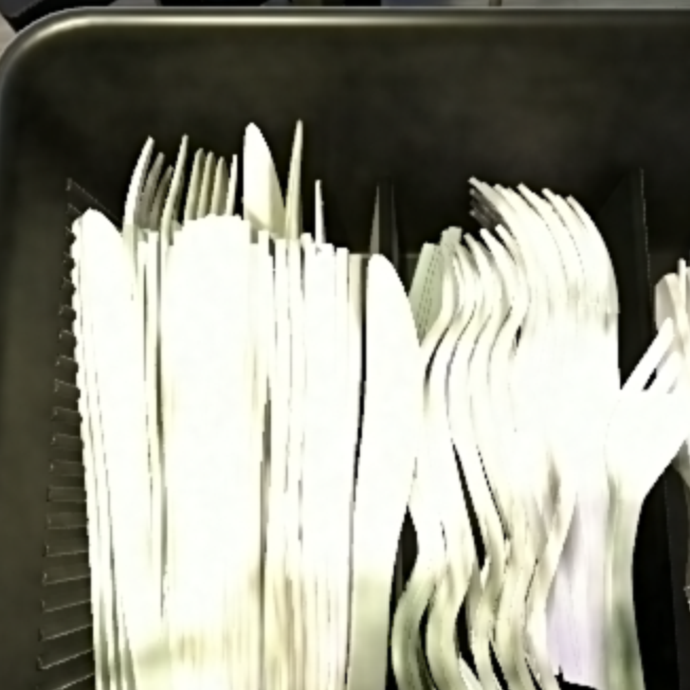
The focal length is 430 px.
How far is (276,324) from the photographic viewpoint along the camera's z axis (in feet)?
0.438

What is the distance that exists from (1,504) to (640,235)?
19.1 cm

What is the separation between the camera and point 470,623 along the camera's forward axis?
0.101m

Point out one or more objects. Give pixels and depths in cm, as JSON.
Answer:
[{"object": "fork", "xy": [648, 449], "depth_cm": 11.2}, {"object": "white forks", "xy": [555, 367], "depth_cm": 12.6}]

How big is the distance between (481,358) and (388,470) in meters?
0.041

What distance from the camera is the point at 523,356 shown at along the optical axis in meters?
0.127

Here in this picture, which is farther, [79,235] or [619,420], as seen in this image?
[79,235]

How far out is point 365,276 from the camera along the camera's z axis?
0.185 m

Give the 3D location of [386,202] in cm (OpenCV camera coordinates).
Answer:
(1.6, -3.8, 15.9)

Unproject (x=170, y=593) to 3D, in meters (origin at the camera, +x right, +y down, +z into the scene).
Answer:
(-0.049, 0.073, 0.110)

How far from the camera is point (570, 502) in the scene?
0.356 ft

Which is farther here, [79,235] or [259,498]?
[79,235]

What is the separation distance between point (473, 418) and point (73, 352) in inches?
4.49

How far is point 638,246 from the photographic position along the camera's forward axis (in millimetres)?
143

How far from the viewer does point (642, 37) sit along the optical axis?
12.8 cm

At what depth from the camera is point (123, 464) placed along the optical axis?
0.387 feet

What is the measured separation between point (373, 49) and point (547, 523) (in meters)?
0.132
